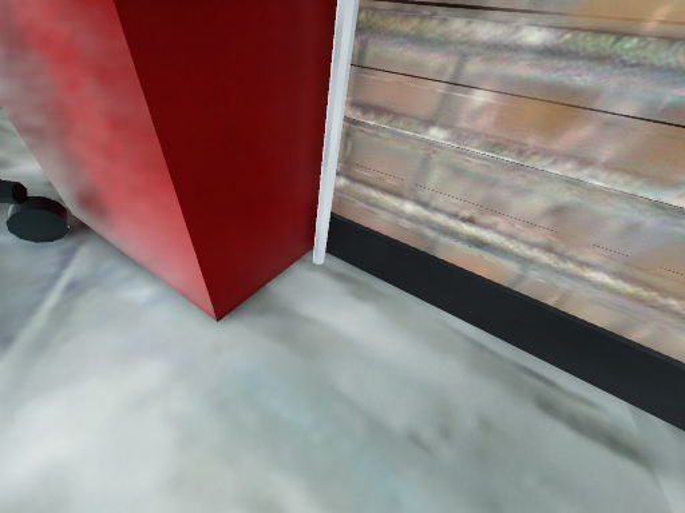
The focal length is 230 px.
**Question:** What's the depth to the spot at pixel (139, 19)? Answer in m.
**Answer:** 0.135

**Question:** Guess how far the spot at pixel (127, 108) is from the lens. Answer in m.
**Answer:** 0.168

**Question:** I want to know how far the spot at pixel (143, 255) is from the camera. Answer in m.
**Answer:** 0.334

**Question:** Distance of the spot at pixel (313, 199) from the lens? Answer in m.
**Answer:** 0.392

